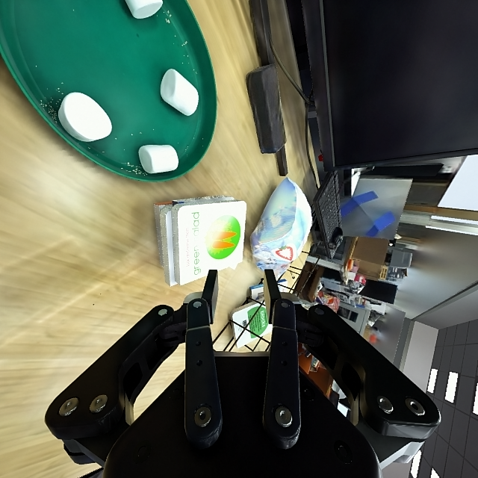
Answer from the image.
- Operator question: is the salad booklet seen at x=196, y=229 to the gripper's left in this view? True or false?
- true
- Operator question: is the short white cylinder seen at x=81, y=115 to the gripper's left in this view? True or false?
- true
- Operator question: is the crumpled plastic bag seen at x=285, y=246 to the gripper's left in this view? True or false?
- false
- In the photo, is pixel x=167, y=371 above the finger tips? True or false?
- false
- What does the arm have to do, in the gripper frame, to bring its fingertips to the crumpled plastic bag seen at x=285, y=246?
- right: 8.3 cm; down: 5.6 cm; forward: 18.4 cm
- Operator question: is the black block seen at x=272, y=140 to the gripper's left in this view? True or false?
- false
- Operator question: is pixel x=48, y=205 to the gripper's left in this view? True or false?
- true
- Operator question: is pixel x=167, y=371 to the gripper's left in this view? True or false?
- true
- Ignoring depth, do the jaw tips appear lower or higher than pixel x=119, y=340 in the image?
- higher
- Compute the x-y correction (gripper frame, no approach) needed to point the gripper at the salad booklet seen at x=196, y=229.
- left: 4.7 cm; up: 2.0 cm
